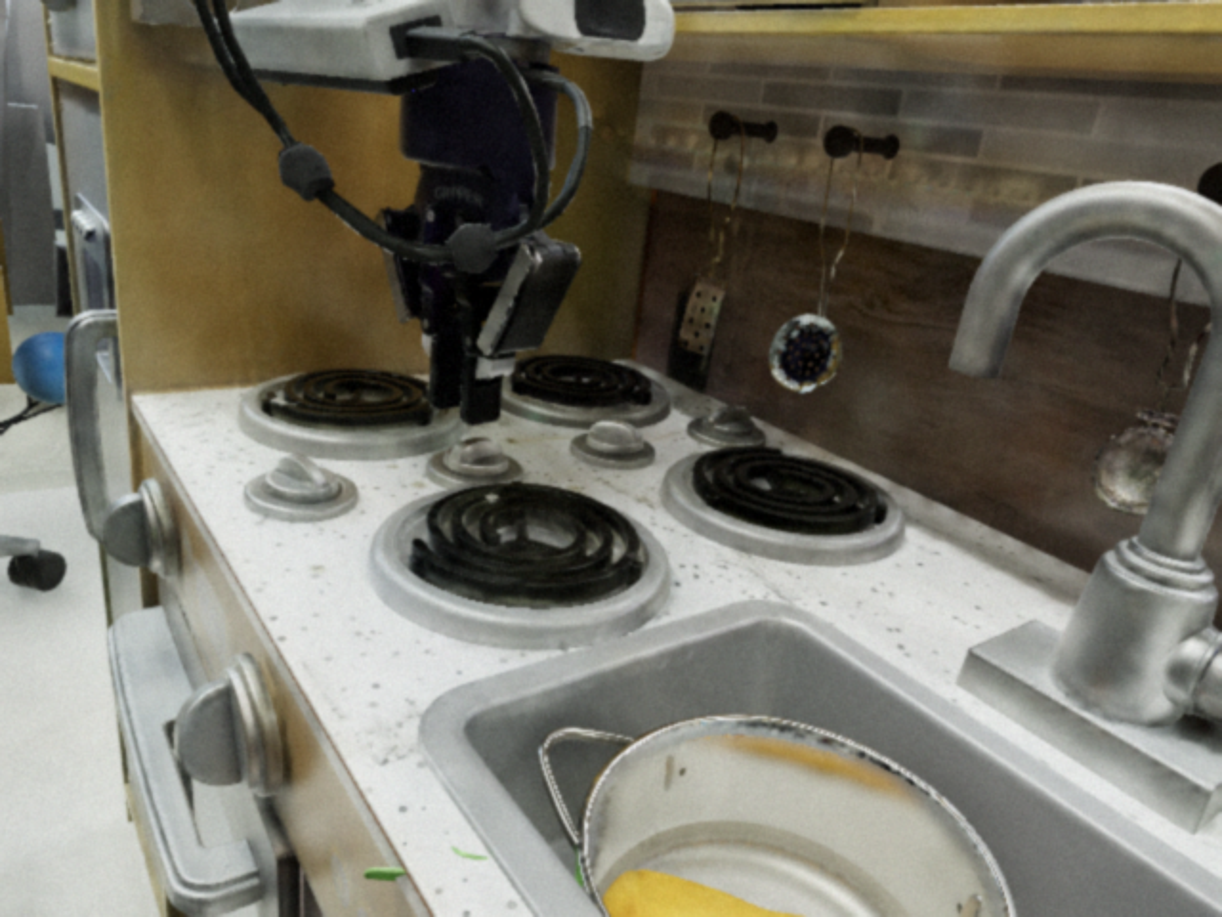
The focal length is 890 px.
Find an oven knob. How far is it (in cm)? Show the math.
Position in the image: (209, 759)
Opposite edges: (204, 686), (224, 784)
Span in pixels = √((224 - 204)² + (784 - 686)²) = 100 px
Physical span ≈ 4.0 cm
Depth = focal length · physical span / span in pixels = 890 · 4.0 / 100 = 35.6 cm
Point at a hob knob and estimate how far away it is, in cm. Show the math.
Position in the image: (478, 457)
Opposite edges: (445, 456), (505, 456)
Span in pixels = 505 - 445 = 60 px
Physical span ≈ 3.5 cm
Depth = focal length · physical span / span in pixels = 890 · 3.5 / 60 = 51.9 cm
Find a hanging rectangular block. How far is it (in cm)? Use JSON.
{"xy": [705, 339], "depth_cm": 59.3}
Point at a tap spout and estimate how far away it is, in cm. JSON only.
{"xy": [1171, 228], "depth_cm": 28.5}
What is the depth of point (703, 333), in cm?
59.4
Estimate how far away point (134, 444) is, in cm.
55.5
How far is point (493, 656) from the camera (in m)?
0.33
